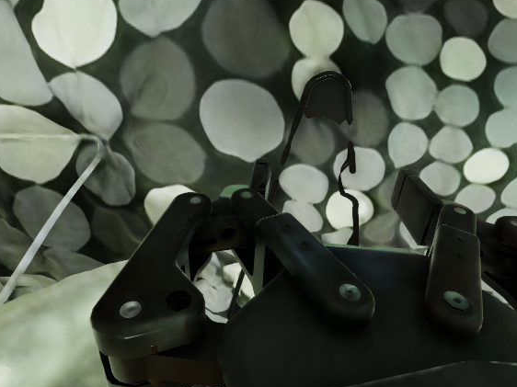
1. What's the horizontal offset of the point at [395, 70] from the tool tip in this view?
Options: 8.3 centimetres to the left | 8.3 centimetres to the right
8.3 centimetres to the right
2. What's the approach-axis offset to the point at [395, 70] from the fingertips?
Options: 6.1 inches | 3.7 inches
6.1 inches
